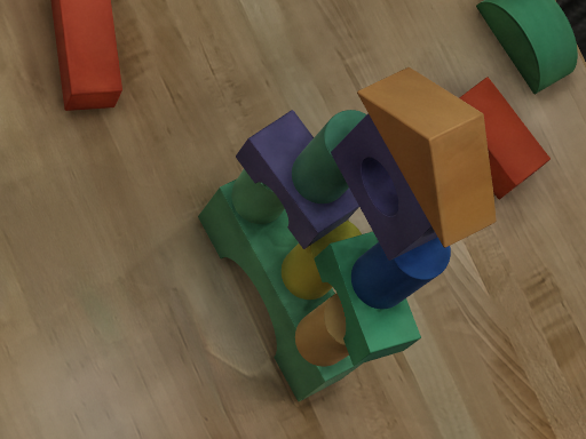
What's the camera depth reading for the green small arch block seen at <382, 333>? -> approximately 4.6 ft
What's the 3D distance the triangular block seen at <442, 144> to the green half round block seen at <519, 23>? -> approximately 1.4 ft
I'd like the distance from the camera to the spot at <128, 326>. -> approximately 5.1 ft
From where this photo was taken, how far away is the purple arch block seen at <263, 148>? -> approximately 4.6 ft
